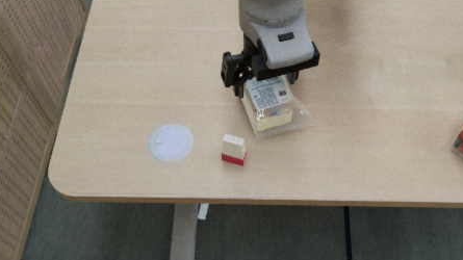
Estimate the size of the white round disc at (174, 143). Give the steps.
Real size ≈ 7.7 cm
Endpoints: (147, 143), (193, 143)
Apparent size = 193 - 147 = 46 px
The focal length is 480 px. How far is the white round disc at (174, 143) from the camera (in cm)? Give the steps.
Depth = focal length * real size / apparent size = 480 * 7.7 / 46 = 80.3 cm
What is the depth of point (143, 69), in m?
0.909
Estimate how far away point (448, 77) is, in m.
0.907
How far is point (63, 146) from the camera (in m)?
0.820
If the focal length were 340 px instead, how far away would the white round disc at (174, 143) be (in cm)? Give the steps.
Depth = focal length * real size / apparent size = 340 * 7.7 / 46 = 56.9 cm
